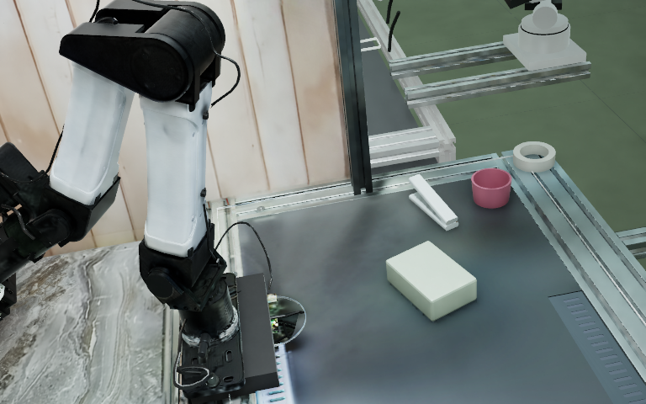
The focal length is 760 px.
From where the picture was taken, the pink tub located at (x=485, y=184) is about 114.3 cm away.
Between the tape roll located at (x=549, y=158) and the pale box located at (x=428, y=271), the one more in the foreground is the pale box.
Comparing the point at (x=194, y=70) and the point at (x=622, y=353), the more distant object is the point at (x=622, y=353).
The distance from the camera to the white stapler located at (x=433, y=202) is 109.0 cm.
